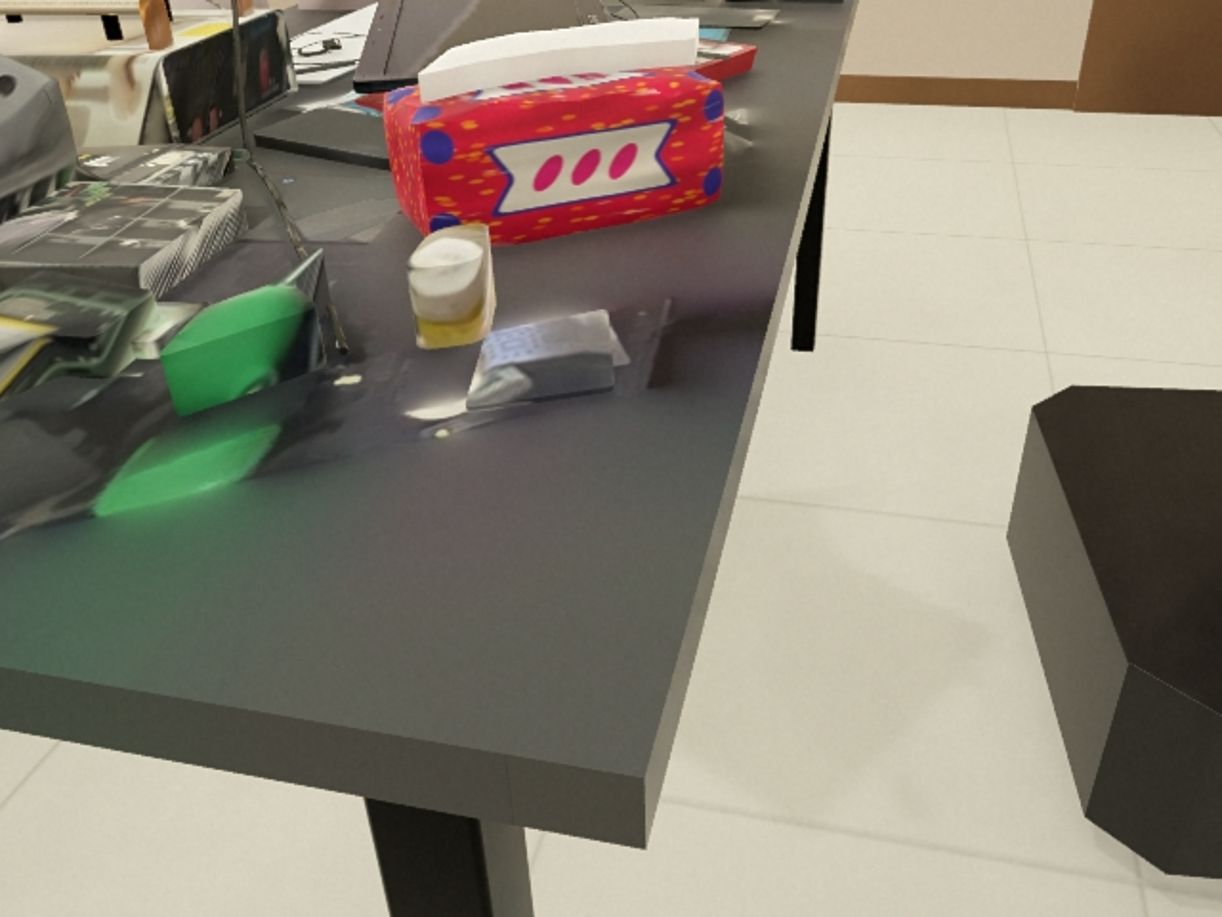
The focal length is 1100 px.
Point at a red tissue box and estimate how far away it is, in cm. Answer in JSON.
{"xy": [564, 117], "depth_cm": 61.3}
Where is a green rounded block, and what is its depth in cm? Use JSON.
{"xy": [237, 362], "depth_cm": 48.3}
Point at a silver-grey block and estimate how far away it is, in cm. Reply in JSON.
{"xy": [564, 358], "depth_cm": 50.4}
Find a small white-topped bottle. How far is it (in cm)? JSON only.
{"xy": [445, 262], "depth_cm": 50.9}
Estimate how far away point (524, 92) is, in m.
0.621
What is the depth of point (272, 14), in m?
0.906
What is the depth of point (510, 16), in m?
1.065
